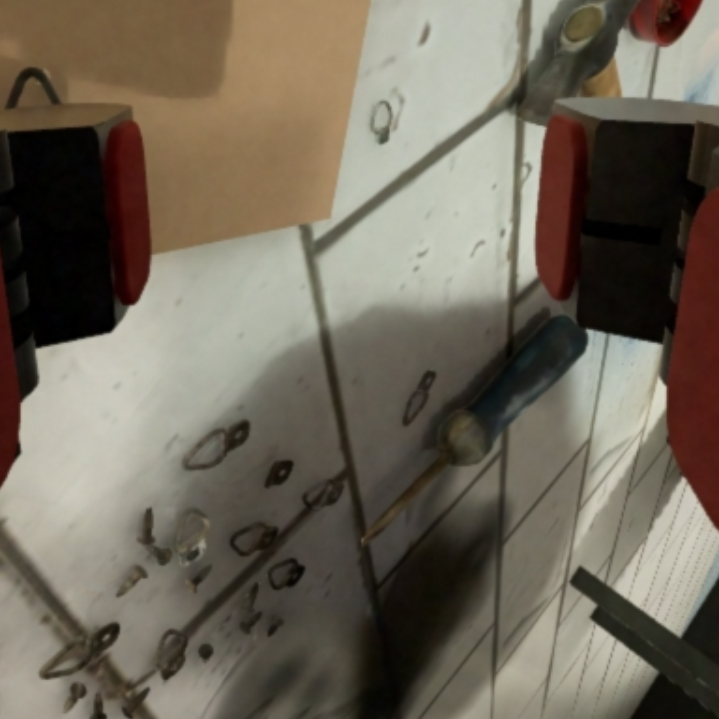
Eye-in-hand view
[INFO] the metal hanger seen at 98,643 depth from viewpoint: 27.4cm
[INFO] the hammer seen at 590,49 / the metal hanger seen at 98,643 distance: 30.0cm
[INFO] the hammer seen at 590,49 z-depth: 30.8cm
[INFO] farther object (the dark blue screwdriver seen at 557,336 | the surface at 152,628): The dark blue screwdriver seen at 557,336
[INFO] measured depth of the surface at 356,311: 30.3cm
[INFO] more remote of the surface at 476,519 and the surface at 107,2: The surface at 476,519
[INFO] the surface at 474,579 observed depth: 60.4cm
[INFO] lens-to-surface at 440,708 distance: 70.6cm
